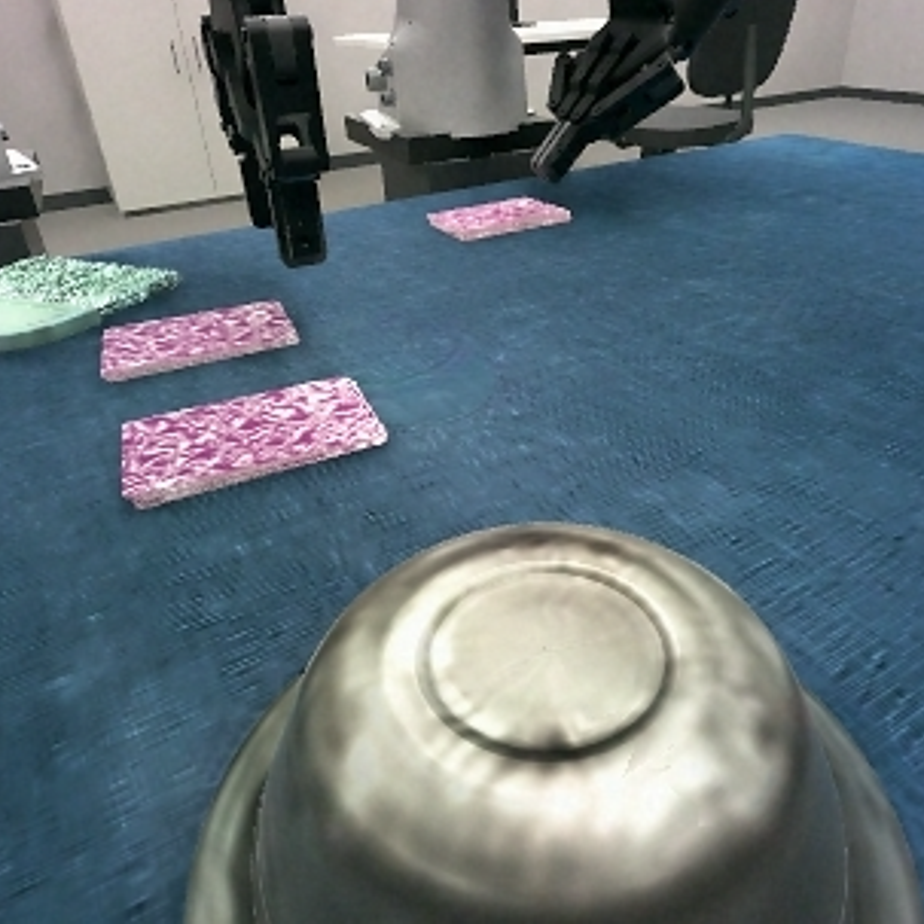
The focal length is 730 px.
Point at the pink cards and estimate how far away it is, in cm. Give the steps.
Pixel: (245, 327)
Opposite edges: (101, 357), (289, 317)
Size in the image = sqrt((289 - 101)**2 + (357 - 317)**2) = 192 px
Actual size ~ 8.9 cm
Depth = focal length * actual size / size in the image = 730 * 8.9 / 192 = 33.8 cm
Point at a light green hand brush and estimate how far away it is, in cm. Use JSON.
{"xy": [28, 306], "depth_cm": 38.9}
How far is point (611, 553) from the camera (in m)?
0.142
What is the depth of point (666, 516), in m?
0.229
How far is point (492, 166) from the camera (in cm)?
75.5
